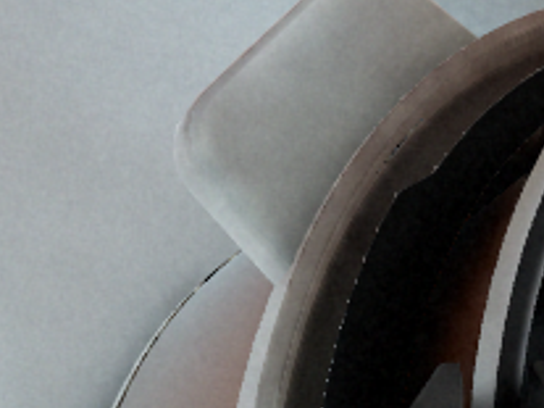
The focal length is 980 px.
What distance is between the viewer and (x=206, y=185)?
0.200 meters

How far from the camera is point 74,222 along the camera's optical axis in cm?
39.8

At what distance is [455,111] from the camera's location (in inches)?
8.83

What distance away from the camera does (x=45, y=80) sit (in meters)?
0.411

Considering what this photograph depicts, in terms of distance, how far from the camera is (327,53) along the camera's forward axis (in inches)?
8.43

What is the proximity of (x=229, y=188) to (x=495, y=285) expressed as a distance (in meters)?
0.064

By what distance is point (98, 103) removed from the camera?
1.361ft

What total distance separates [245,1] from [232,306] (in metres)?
0.230

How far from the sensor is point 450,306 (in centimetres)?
19.2

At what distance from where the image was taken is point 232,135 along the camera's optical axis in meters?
0.201

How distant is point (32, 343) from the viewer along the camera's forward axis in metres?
0.381

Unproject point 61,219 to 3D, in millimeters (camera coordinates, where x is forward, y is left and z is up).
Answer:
(397, 79, -5)

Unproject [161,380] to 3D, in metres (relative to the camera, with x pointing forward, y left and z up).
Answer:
(0.299, 0.031, -0.050)

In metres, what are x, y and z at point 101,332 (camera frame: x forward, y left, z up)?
(0.390, 0.062, -0.047)
